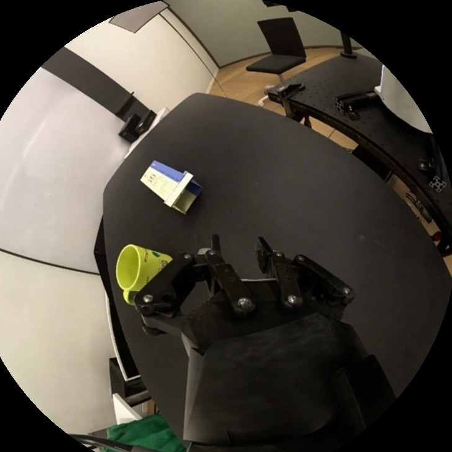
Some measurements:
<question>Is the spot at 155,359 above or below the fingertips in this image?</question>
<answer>below</answer>
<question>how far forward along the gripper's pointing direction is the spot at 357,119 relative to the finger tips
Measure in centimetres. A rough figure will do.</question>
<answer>11</answer>
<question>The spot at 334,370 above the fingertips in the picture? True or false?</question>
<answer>false</answer>
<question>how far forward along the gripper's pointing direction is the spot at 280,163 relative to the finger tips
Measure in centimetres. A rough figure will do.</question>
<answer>16</answer>
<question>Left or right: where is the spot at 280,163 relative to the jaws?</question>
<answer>right</answer>
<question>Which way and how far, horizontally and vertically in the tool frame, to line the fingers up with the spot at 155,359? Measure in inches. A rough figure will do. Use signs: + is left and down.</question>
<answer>(6, 12)</answer>
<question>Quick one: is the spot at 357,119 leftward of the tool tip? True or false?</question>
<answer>false</answer>
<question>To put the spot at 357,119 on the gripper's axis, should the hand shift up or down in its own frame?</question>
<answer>up</answer>
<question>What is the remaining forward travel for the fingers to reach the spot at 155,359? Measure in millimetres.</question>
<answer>12</answer>
